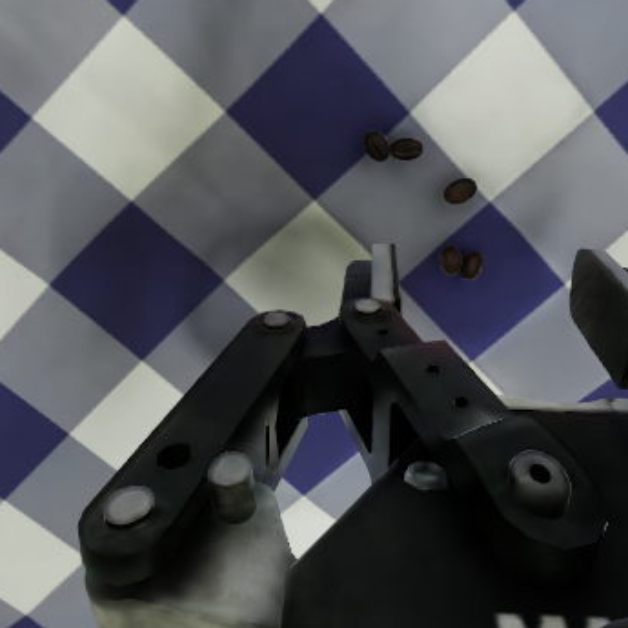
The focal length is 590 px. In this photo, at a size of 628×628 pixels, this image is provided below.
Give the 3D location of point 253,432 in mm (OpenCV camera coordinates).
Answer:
(-9, 17, 98)

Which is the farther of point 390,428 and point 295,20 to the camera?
point 295,20

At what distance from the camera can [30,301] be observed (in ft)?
0.70

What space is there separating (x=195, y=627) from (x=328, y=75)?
0.14 meters

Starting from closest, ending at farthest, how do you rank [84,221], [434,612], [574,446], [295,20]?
[434,612], [574,446], [295,20], [84,221]

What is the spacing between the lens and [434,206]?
0.609 feet

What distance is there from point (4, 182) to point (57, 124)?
1.08 inches

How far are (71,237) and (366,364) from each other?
13.4cm

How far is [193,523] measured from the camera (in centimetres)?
8.6

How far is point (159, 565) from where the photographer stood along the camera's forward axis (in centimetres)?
7.8

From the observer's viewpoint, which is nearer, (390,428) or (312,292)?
(390,428)

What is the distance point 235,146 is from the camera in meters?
0.18

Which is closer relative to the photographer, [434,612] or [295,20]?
[434,612]

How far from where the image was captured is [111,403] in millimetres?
233

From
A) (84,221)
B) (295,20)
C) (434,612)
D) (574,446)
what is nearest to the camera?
(434,612)

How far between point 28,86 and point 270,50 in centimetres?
7.5

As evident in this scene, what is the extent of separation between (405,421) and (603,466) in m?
0.03

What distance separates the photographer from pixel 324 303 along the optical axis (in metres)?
0.21

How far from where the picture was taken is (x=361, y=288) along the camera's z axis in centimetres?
14.3

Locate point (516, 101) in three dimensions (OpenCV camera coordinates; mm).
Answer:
(62, -65, 167)

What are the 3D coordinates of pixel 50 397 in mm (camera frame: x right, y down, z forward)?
(-94, 28, 234)

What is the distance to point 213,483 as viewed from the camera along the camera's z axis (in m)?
0.08
